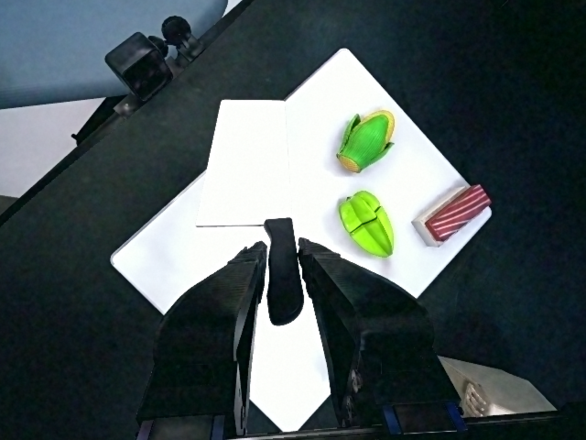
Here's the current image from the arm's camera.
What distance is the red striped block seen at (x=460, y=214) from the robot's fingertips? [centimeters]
Roughly 25.3 centimeters
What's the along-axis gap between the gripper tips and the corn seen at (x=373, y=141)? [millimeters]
Roughly 162 millimeters
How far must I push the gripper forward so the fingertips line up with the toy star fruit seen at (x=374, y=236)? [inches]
Roughly 4.5 inches
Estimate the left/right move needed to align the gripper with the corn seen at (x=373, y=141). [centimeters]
Right 10.4 centimeters
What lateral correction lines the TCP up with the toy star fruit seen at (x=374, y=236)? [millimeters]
Right 103 millimeters
